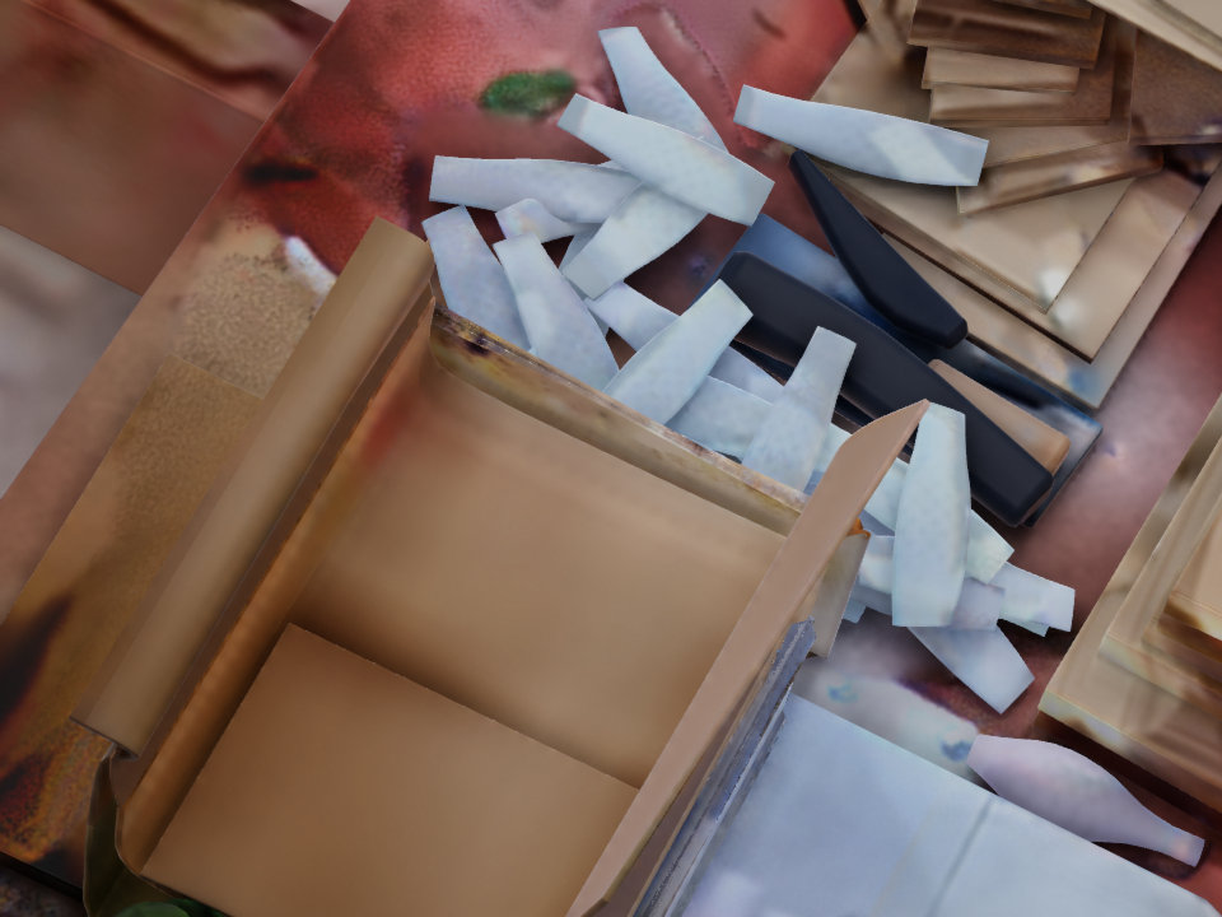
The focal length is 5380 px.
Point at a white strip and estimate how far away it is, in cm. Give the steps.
Pixel: (892, 147)
Endpoints: (735, 112), (982, 167)
Size in the image = √((982 − 735)² + (167 − 112)²) = 253 px
Real size ≈ 9.1 cm
Distance = focal length × real size ÷ size in the image = 5380 × 9.1 ÷ 253 = 193.5 cm
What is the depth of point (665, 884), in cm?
172.4
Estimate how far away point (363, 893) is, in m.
1.71
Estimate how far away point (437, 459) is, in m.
1.79
